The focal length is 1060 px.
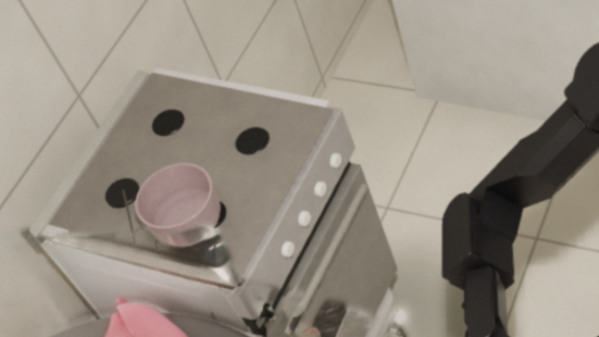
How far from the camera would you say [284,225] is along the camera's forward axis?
217.7 centimetres

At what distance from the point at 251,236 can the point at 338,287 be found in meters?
0.420

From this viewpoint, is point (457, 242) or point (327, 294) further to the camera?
point (327, 294)

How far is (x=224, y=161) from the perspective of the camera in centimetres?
226.1

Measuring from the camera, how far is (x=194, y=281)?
209.0cm

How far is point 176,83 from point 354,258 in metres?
0.583

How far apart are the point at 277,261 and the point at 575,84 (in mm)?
768

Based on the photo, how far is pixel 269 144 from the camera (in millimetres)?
2257

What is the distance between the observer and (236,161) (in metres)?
2.252

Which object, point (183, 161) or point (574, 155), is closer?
point (574, 155)

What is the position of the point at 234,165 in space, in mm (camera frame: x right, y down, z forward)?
(-137, -6, 2246)

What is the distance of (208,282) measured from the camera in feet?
6.820

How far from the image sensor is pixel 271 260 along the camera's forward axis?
7.079 ft

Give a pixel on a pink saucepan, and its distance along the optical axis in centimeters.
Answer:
[170,197], 220.6 centimeters

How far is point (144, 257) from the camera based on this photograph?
216.1 centimetres

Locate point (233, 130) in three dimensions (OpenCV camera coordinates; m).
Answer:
(-0.143, -0.081, 2.308)

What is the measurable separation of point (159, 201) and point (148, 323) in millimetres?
249

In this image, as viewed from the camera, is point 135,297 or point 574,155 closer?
point 574,155
